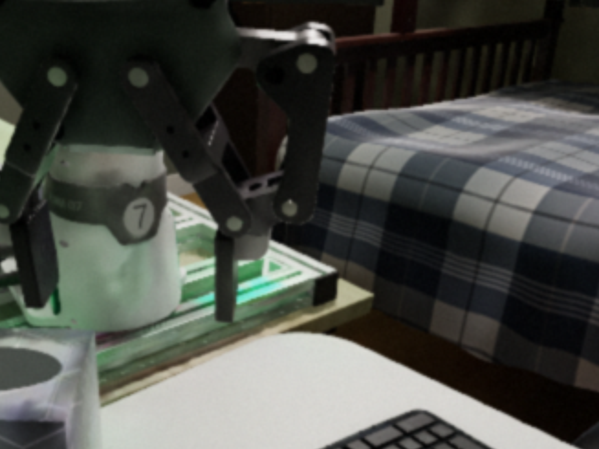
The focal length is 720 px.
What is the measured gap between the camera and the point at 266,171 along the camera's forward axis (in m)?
1.97

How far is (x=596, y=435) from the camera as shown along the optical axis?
781mm

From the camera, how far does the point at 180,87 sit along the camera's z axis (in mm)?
220

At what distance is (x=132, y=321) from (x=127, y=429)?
119 millimetres

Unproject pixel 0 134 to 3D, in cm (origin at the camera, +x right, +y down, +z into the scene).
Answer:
(-63.9, -19.4, 148.5)

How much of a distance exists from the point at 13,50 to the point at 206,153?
6.7 cm

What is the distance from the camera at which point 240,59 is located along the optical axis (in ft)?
0.73

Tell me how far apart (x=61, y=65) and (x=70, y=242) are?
46.7 centimetres

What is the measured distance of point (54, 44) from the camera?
0.21 metres

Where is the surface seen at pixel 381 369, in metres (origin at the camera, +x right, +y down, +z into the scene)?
(0.079, 0.143, 0.718)

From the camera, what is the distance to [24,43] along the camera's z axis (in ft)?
0.70

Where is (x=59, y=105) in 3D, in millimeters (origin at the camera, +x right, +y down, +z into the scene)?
(-74, -37, 217)

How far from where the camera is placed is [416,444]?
0.58m

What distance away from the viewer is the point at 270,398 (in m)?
0.65

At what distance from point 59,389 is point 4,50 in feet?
0.85

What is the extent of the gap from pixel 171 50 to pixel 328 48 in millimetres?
46

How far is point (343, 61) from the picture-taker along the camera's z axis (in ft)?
6.89
